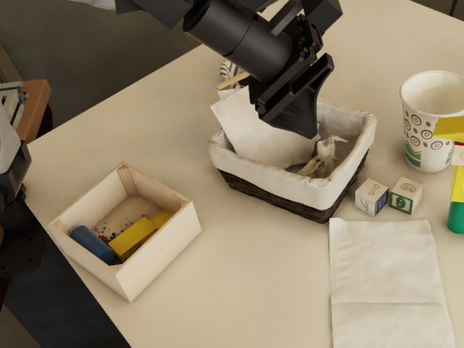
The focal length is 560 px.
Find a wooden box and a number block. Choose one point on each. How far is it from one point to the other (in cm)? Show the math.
Wooden box: at (146, 196), depth ≈ 77.9 cm
Number block: at (406, 201), depth ≈ 69.4 cm
Gap in the image plane ≈ 33.8 cm
Depth gap = 77.9 − 69.4 = 8.5 cm
Distance = √(gap in the image plane² + depth gap²) = √(33.8² + 8.5²) = 34.9 cm
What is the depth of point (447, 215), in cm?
67.6
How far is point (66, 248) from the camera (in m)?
0.719
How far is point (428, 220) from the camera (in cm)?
69.6
